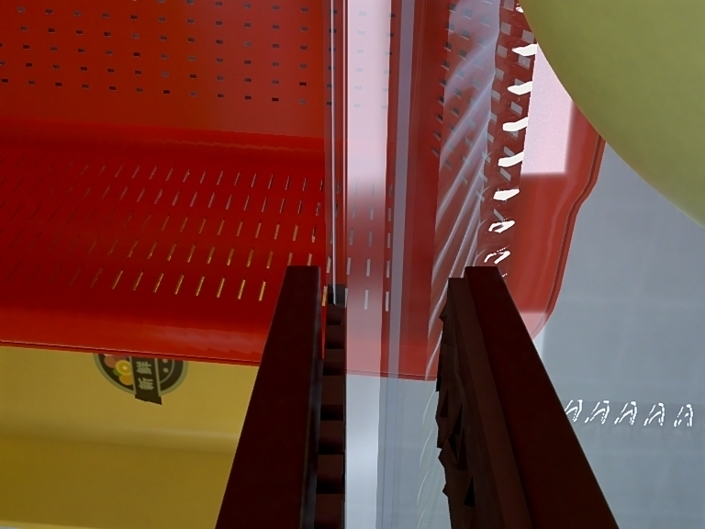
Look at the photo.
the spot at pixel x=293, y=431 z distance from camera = 0.057 m.
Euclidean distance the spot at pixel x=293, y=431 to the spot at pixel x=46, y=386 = 0.364 m.
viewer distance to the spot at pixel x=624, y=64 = 0.061 m.
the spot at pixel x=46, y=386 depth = 0.379 m.
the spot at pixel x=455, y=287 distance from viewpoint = 0.077 m.
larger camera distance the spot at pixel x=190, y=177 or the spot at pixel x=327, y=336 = The spot at pixel x=190, y=177.
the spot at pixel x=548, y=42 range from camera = 0.070 m.
